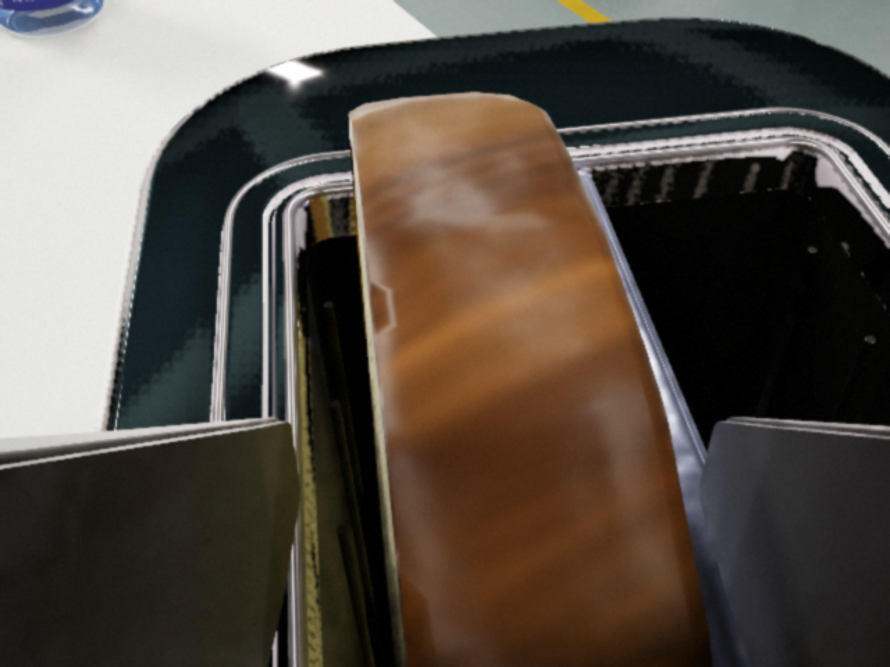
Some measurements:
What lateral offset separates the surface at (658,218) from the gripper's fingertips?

right by 3.2 centimetres

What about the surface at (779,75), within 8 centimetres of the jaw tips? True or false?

false

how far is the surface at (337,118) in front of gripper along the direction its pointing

9.0 centimetres

